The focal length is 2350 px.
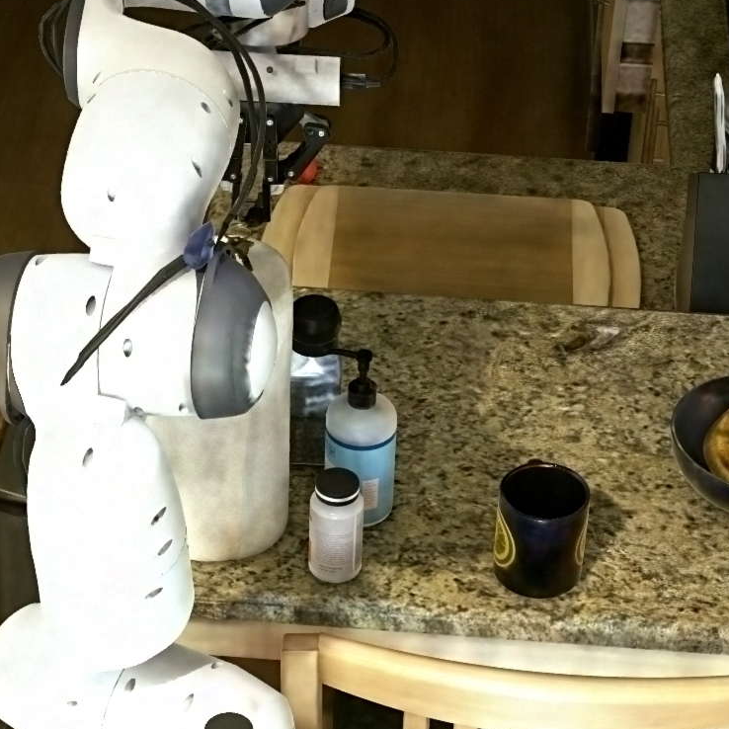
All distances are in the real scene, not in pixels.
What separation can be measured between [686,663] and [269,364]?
2.446ft

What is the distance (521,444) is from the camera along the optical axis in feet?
7.73

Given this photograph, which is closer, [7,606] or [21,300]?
[21,300]

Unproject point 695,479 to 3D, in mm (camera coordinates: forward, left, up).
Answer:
(2246, -317, -110)

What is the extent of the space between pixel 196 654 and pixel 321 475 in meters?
0.39

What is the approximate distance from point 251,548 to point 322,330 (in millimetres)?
216

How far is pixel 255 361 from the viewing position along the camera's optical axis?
5.238ft

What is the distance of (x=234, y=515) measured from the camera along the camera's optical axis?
2.17 metres

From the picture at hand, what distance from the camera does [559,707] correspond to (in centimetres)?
199.5

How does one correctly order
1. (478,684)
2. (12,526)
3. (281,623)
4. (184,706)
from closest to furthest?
(184,706), (478,684), (281,623), (12,526)

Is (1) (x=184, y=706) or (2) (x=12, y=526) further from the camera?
(2) (x=12, y=526)

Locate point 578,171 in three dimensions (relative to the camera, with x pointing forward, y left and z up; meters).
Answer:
(2.969, -0.270, 0.244)

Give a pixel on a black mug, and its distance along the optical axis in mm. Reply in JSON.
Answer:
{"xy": [536, 544], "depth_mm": 2136}

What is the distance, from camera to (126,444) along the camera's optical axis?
62.58 inches

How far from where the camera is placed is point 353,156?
9.774 ft

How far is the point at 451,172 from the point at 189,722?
1.35m

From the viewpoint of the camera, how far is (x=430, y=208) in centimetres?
283.2

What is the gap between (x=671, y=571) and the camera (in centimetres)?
221.4
